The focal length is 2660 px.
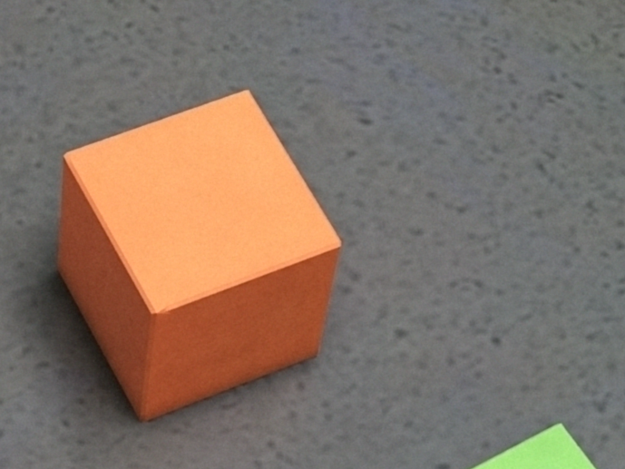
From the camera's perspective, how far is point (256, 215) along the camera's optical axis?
717mm

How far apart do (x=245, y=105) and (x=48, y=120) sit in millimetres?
86

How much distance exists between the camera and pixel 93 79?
0.81m

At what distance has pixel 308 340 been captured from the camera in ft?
2.46

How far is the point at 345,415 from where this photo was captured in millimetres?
752

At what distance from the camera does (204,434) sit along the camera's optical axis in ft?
2.44

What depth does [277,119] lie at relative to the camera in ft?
2.65

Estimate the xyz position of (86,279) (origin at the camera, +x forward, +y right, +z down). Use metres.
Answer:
(0.743, -0.063, 0.013)

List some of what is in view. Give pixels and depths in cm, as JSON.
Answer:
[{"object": "orange block", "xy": [192, 259], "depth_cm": 70.7}]

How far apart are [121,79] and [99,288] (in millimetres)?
98

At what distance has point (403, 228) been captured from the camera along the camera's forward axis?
0.79m

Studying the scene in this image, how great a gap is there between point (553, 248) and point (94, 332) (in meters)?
0.14

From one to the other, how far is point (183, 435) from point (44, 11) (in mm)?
156

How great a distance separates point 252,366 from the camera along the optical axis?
0.75 metres

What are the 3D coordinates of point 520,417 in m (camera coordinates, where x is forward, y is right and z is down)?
(0.757, 0.059, 0.052)
